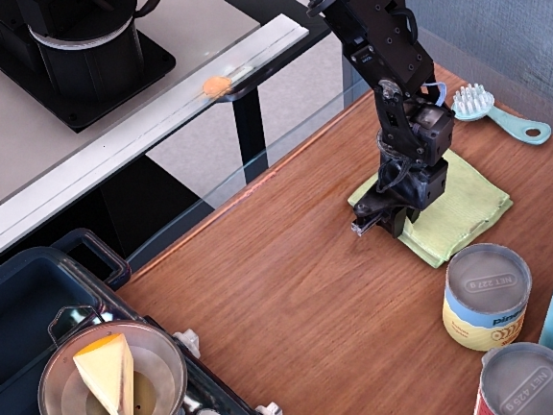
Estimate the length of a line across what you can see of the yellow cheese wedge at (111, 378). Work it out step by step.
Actual size ≈ 3.2 cm
Opposite edges: (88, 387), (133, 370)
Size in pixels = √((133 - 88)² + (387 - 370)²) = 48 px
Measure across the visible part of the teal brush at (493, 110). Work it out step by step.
Actual size ≈ 9.7 cm
Opposite edges: (453, 96), (550, 130)
Size in pixels = √((550 - 453)² + (130 - 96)²) = 103 px
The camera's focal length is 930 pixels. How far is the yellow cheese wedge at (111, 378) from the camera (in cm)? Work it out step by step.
Distance = focal length · actual size / size in pixels = 930 · 3.2 / 48 = 62.0 cm
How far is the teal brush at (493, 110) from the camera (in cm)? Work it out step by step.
Distance = focal length · actual size / size in pixels = 930 · 9.7 / 103 = 87.6 cm
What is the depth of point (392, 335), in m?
0.74
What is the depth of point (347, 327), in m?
0.74
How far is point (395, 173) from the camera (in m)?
0.71
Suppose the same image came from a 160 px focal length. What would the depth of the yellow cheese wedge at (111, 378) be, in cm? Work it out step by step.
Distance = focal length · actual size / size in pixels = 160 · 3.2 / 48 = 10.7 cm
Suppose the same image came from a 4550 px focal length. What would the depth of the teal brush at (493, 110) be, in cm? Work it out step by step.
Distance = focal length · actual size / size in pixels = 4550 · 9.7 / 103 = 428.5 cm
